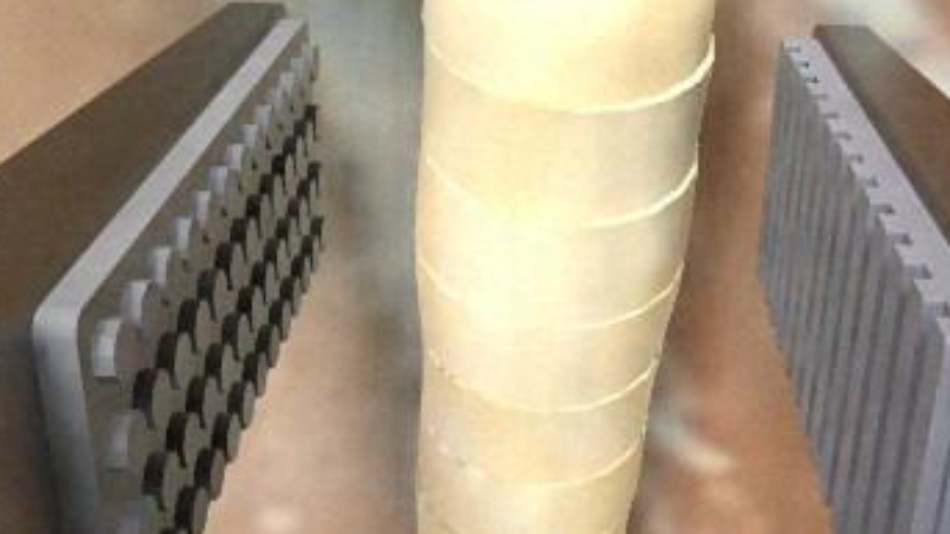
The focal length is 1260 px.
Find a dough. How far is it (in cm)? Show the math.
Location: (466, 242)
Opposite edges: (415, 227), (686, 241)
Apparent size = √((686 − 415)² + (241 − 227)²) = 271 px
Actual size ≈ 2.4 cm
Depth = focal length × actual size / apparent size = 1260 × 2.4 / 271 = 11.2 cm
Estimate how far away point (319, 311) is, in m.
0.140
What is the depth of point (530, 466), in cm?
12.4
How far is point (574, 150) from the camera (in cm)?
10.1
